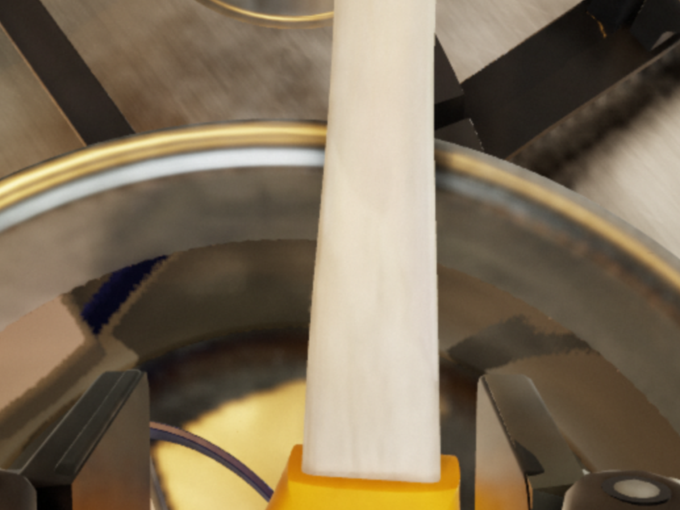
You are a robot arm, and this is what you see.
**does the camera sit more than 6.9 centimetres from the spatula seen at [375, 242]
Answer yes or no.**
Yes.

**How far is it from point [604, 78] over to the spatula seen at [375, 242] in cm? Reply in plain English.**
Estimated: 18.5 centimetres.

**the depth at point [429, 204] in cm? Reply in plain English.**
Roughly 14.2 centimetres.

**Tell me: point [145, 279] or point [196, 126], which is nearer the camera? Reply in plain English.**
It's point [196, 126].

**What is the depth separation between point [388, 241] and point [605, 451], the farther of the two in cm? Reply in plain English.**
It's 7.0 centimetres farther away.

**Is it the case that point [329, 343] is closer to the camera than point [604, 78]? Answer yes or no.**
Yes.

